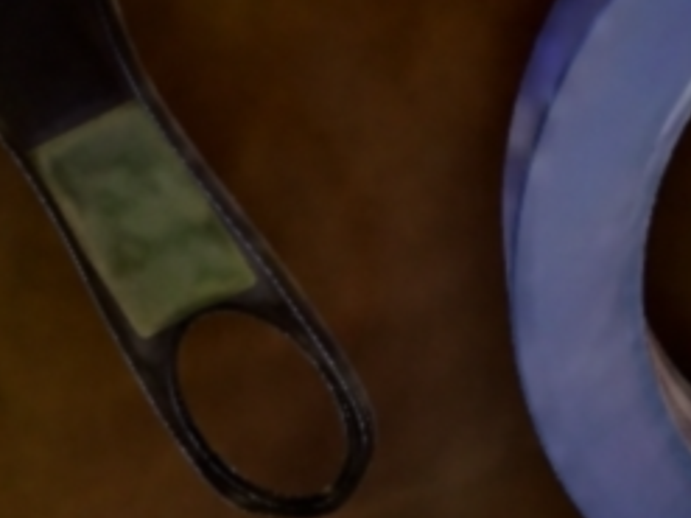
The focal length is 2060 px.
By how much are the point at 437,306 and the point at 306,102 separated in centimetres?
3.2

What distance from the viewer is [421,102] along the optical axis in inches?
10.04

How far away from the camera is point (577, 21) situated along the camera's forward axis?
229mm

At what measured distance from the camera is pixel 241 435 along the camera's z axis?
27.3cm

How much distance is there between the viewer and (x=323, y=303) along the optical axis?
266 mm

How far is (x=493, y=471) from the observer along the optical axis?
274 millimetres

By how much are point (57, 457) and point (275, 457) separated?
0.096ft

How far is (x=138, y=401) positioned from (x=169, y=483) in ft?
0.04

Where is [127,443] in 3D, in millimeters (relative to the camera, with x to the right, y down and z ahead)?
(-29, 25, 274)

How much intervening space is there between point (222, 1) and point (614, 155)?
0.05 m

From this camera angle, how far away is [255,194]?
0.26m

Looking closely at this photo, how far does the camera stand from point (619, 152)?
0.23 metres

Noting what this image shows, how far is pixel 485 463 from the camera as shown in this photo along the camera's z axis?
10.77 inches

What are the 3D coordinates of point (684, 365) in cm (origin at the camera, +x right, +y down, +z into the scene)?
(4.4, 1.4, 26.7)

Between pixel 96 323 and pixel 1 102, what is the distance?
0.181 ft

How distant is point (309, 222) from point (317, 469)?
0.04 m

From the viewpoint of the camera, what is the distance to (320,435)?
27.3 cm

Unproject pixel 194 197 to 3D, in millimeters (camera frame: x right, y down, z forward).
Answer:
(-16, -7, 224)
